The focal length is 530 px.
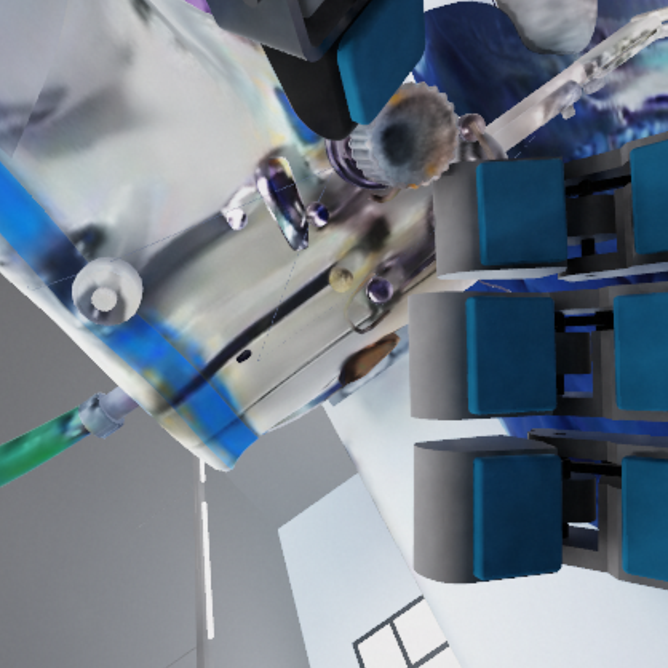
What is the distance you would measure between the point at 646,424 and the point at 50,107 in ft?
1.219

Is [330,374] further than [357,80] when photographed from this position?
Yes

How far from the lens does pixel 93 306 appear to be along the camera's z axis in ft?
0.398

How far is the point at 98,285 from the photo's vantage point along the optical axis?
4.73 inches

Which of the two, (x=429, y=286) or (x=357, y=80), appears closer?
(x=357, y=80)

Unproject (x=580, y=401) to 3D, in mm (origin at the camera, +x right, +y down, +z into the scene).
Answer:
(51, 14, 112)

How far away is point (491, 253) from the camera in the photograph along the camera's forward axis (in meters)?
0.115

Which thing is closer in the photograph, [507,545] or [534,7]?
[507,545]

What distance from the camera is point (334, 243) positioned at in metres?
0.154

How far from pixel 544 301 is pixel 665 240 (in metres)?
0.029

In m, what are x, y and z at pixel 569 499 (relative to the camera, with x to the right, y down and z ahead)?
(0.049, 0.034, 0.112)

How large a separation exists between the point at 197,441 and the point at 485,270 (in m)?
0.098

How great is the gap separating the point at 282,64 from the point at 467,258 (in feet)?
0.178

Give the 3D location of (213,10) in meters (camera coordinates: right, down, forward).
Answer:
(-0.020, -0.052, 0.086)

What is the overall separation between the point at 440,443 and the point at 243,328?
0.072 meters

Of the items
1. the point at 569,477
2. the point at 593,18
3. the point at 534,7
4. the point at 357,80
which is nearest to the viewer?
the point at 357,80

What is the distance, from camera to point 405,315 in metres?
0.167

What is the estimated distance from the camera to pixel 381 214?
15.6 centimetres

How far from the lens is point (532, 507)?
100mm

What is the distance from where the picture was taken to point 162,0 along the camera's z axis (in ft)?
0.405

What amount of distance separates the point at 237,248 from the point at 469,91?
0.216 metres

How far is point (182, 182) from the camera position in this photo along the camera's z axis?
0.432ft

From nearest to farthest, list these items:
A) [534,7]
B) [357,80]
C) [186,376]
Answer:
1. [357,80]
2. [186,376]
3. [534,7]
